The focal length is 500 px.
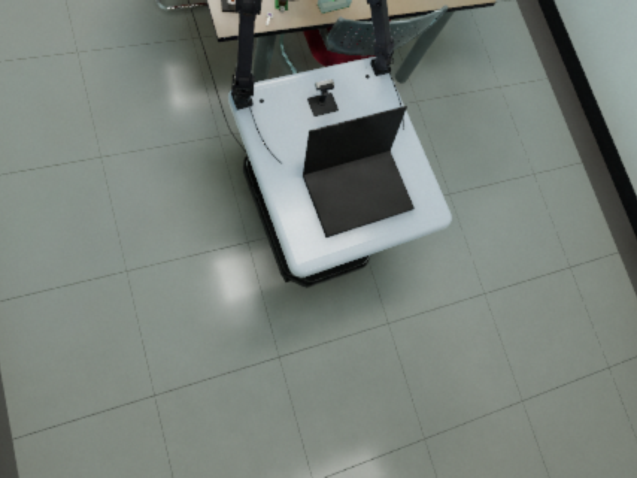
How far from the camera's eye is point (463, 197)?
288.4 cm

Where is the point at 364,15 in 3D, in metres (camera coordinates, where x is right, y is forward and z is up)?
(0.200, 2.139, 0.964)

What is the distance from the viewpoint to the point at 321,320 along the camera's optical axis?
2536 millimetres

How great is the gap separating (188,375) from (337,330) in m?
0.759

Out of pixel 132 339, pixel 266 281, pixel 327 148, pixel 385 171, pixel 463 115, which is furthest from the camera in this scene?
pixel 463 115

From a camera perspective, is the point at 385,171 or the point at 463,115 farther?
the point at 463,115

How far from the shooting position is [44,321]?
2.266 metres

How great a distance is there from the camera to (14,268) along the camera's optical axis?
2294 millimetres

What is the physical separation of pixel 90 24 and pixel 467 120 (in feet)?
7.228

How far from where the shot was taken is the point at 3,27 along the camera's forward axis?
255.3 cm

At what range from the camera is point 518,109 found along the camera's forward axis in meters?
3.121

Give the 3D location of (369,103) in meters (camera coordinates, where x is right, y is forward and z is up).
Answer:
(0.209, 2.038, 0.556)

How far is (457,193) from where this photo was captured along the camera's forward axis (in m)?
2.882

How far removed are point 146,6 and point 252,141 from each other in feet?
4.708

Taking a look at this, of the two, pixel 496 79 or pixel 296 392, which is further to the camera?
pixel 496 79

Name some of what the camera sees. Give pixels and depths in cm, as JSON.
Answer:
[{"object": "laptop", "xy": [349, 163], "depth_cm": 192.7}]

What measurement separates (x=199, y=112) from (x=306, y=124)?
0.954 metres

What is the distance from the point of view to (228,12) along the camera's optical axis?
2.002 m
